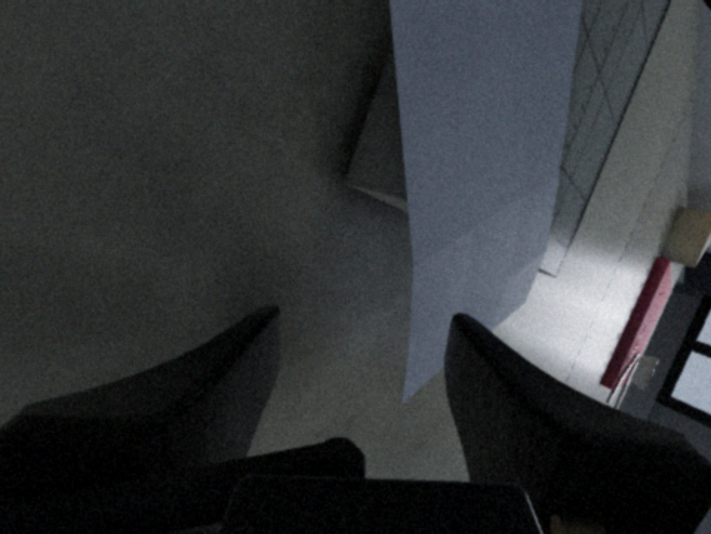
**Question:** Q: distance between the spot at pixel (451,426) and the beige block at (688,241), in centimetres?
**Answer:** 87.0

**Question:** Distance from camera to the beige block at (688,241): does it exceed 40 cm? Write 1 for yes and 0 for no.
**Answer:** 1

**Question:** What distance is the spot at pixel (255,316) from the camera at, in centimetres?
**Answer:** 10.5

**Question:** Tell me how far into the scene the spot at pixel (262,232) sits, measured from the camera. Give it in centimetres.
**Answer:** 12.6

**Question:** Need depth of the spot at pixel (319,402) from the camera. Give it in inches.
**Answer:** 6.8

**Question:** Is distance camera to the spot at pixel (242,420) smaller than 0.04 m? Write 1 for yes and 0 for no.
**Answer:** 0

